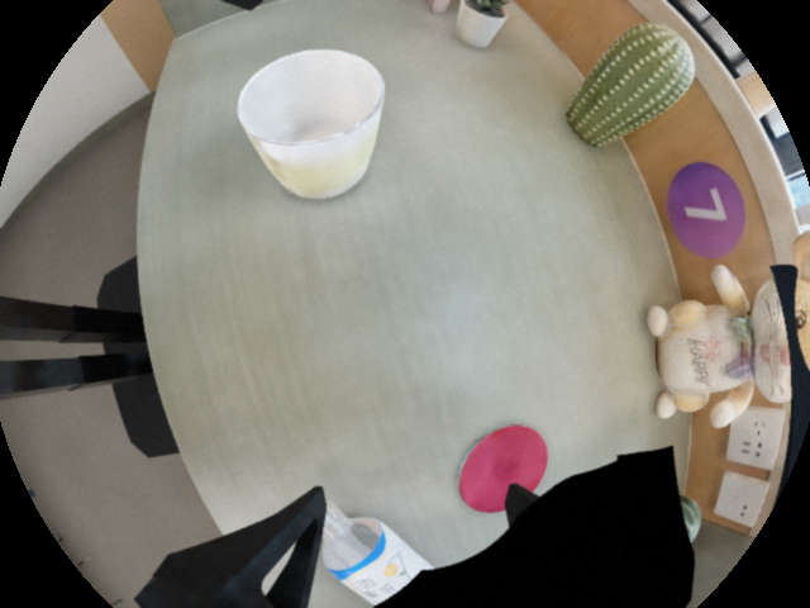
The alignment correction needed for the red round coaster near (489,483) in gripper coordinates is 68 millimeters right and 86 millimeters down.
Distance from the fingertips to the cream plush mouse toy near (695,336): 314 millimeters.
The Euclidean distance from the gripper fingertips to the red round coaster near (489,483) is 148 millimeters.
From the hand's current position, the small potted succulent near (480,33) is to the right.
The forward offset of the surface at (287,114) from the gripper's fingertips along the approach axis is 119 millimeters.
